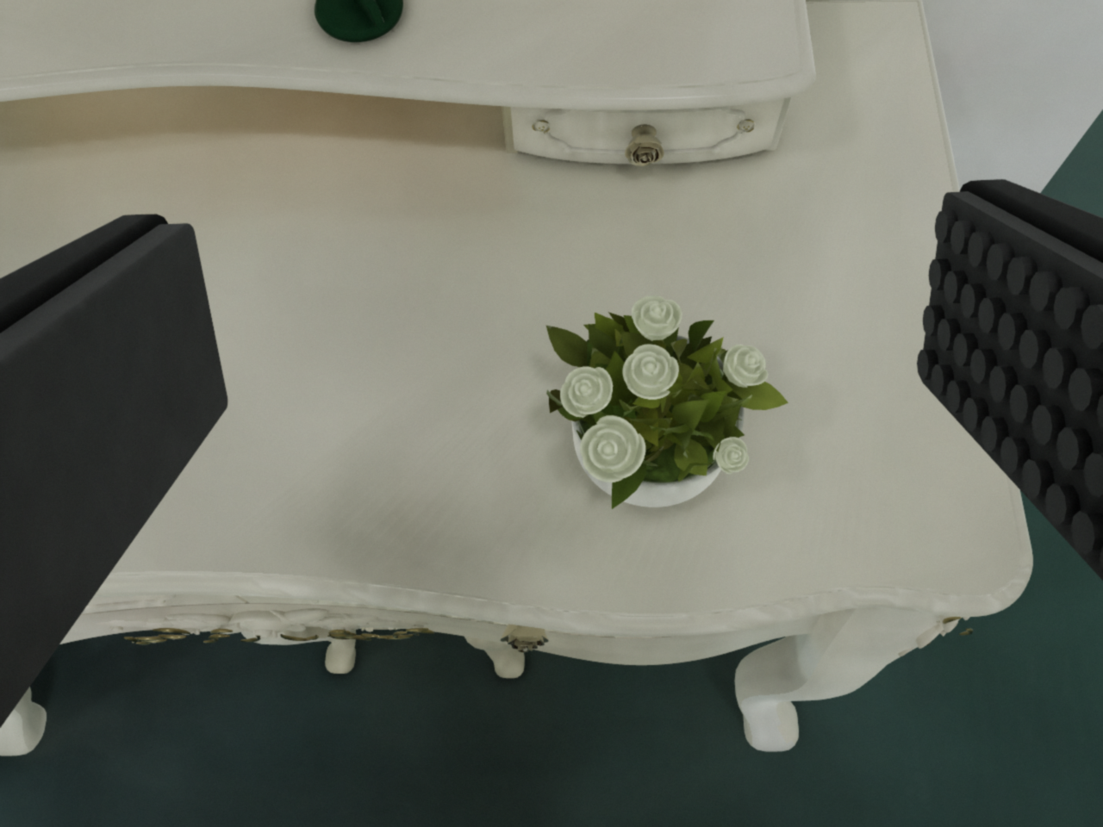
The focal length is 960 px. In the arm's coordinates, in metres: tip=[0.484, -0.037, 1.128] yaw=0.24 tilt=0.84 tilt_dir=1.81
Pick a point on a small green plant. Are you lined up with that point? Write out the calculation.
Small green plant: pixel (651, 414)
Spot straight below the gripper: (571, 770)
Gap right in the picture ~ 0.046 m
Gap up in the picture ~ 0.126 m
Picture right, in the arm's axes = (cos(yaw), sin(yaw)) = (cos(0.24), sin(0.24)) = (0.971, 0.238)
Picture up, in the arm's axes = (-sin(yaw), cos(yaw)) = (-0.238, 0.971)
Move = gap right * picture right + gap up * picture up = 0.046 * (0.971, 0.238) + 0.126 * (-0.238, 0.971) = (0.015, 0.133) m
Target = tip + move = (0.484, -0.037) + (0.015, 0.133) = (0.499, 0.096) m
Length of the move = sqrt(0.015**2 + 0.133**2) = 0.134 m
Lined up (within 0.02 m)? 0.134 >= 0.02, so no
